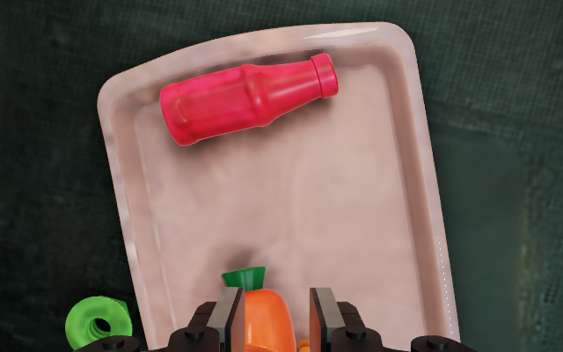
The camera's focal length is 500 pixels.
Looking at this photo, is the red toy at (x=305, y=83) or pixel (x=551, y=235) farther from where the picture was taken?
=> pixel (x=551, y=235)
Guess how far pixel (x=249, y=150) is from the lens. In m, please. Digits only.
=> 0.244
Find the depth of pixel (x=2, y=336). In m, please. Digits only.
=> 0.259
